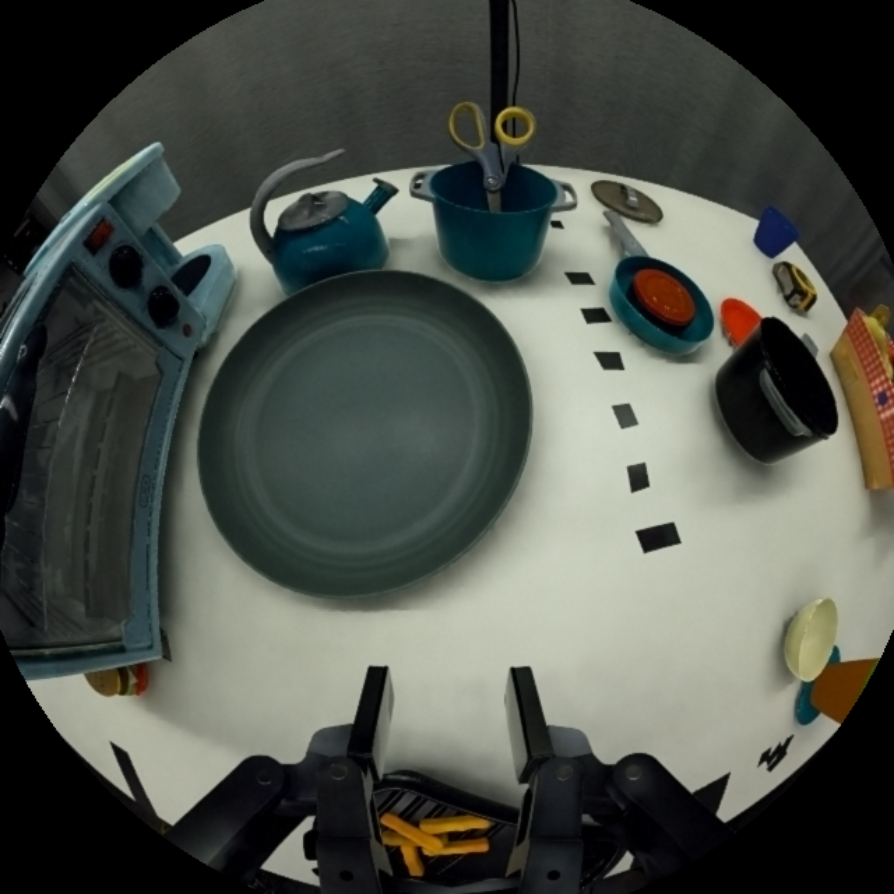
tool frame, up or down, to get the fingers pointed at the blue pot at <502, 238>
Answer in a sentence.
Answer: Go up.
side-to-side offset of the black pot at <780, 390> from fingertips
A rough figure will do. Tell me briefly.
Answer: From here, 0.24 m to the right.
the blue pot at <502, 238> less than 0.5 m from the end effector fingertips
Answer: Yes.
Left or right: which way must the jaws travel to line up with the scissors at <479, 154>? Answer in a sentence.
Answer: It's right for the scissors at <479, 154>.
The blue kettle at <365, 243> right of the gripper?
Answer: No.
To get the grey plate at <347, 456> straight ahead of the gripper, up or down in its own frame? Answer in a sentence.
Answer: It's up in the gripper's frame.
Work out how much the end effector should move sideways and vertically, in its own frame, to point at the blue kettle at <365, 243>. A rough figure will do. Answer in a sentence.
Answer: It's 0.07 m to the left and 0.23 m up.
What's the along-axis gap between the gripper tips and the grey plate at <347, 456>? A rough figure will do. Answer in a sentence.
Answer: The grey plate at <347, 456> is 0.15 m ahead.
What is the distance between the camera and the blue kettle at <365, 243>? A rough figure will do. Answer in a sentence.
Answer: It's 0.25 m away.
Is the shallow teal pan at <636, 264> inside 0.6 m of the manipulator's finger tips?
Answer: Yes.
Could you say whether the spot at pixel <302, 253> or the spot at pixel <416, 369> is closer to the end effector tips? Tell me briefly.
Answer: the spot at pixel <416, 369>
